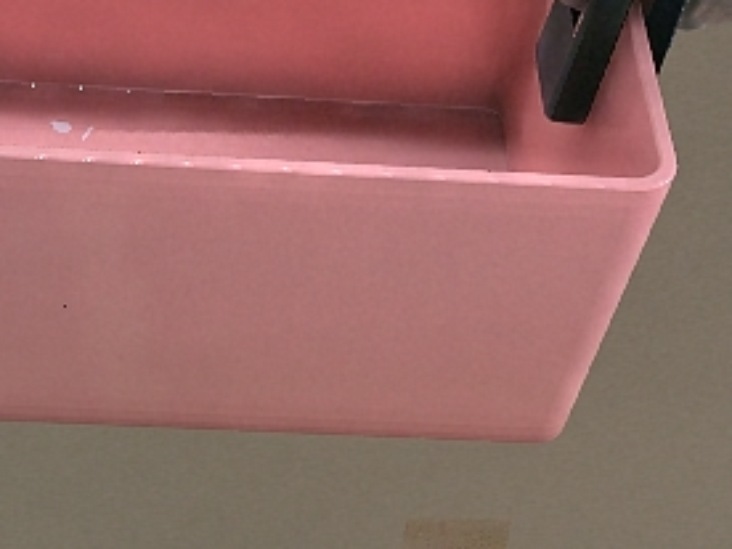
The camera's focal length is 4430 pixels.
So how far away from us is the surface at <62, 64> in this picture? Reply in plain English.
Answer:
It's roughly 858 mm from the lens.
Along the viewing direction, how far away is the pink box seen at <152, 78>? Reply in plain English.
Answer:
Around 862 mm.
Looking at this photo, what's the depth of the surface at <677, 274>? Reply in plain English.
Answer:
Around 1092 mm.
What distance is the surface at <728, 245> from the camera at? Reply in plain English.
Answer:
Roughly 1097 mm from the viewpoint.
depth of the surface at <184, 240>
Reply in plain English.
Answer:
It's about 760 mm away.
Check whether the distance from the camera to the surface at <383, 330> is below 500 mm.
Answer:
no
